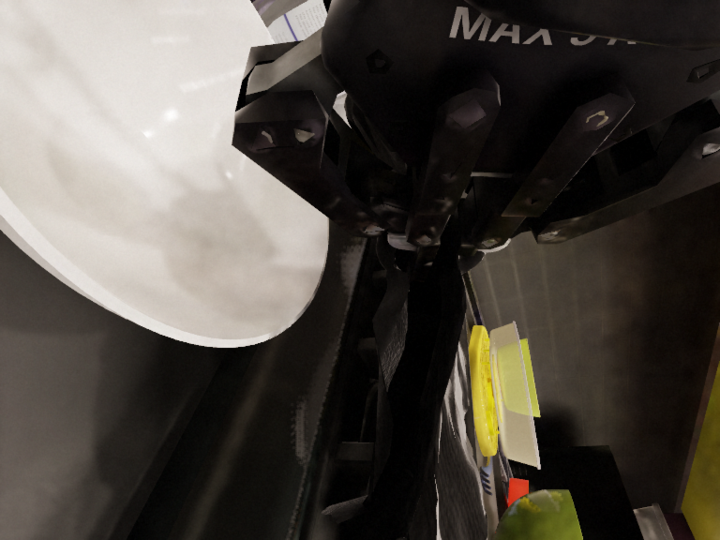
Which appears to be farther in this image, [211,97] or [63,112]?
[211,97]

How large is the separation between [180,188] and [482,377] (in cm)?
44.8

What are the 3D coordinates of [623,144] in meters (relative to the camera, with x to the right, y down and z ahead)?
(0.078, -0.037, 0.109)

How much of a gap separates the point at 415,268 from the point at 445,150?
0.077m

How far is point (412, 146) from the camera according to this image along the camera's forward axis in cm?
8.9

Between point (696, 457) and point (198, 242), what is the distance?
1.333 meters

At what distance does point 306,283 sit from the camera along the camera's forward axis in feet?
0.624

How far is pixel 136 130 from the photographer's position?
0.181m

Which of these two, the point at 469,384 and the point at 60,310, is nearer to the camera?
the point at 60,310

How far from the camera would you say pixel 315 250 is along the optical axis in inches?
8.19

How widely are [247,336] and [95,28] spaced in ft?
0.469

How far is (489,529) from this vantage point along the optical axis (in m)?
0.432

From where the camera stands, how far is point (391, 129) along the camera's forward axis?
0.084 m

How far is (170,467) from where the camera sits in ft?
0.566

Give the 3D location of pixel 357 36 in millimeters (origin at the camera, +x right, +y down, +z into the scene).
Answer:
(0, -41, 65)

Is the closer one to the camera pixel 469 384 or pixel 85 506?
pixel 85 506

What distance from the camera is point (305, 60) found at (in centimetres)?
7.8
